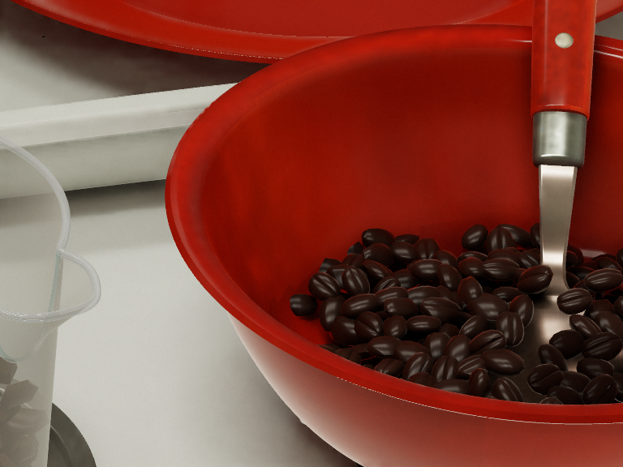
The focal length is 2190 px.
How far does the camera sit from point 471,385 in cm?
49.5

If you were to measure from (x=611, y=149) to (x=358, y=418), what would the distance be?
5.41 inches

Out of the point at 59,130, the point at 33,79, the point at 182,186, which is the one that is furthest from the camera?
the point at 33,79

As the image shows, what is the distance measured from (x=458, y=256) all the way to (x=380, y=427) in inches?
4.55

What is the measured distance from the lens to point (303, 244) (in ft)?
1.790

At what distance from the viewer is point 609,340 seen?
1.659ft

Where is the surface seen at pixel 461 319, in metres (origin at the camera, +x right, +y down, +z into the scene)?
(0.036, 0.021, 0.526)

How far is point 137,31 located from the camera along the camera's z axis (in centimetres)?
61.8

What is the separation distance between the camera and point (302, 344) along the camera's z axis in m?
0.447

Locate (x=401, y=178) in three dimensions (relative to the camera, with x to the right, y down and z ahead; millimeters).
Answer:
(23, -14, 563)

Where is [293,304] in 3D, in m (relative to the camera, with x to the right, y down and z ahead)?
(-0.004, 0.017, 0.534)

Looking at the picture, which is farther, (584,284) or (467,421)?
(584,284)

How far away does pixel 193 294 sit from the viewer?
0.558 metres

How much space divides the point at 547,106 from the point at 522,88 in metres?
0.026

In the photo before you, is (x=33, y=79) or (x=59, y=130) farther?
(x=33, y=79)

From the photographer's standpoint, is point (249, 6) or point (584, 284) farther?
point (249, 6)

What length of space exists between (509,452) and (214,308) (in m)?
0.126

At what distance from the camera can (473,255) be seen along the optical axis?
0.545 meters

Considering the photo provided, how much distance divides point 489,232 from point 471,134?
0.026m

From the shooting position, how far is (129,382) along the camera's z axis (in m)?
0.527

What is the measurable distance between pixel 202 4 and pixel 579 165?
178 mm

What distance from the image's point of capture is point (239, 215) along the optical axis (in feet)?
1.720

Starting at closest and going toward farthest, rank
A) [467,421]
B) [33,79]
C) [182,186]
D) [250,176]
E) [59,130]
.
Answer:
[467,421] → [182,186] → [250,176] → [59,130] → [33,79]
